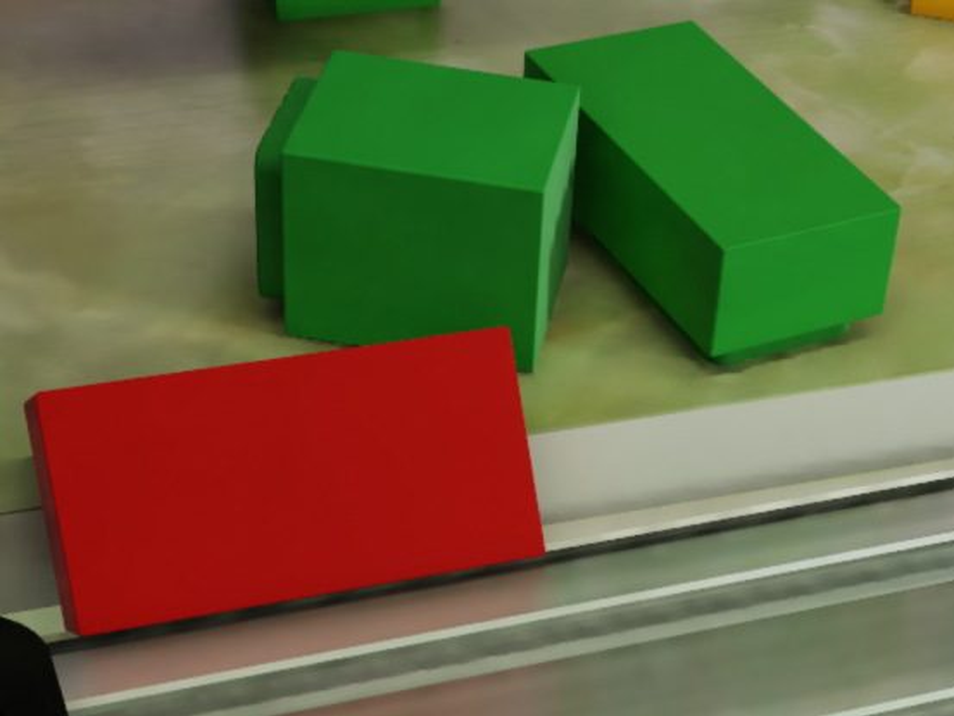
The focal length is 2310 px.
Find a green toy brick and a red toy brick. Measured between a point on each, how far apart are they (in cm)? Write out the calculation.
Green toy brick: pixel (816, 238), depth ≈ 34.4 cm
Red toy brick: pixel (195, 456), depth ≈ 30.3 cm
Gap across the image ≈ 9.2 cm
Depth gap = 34.4 − 30.3 = 4.1 cm
Straight-line distance = √(gap across the image² + depth gap²) = √(9.2² + 4.1²) = 10.1 cm
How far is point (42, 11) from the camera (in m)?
0.422
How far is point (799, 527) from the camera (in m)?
0.332
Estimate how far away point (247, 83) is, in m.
0.409
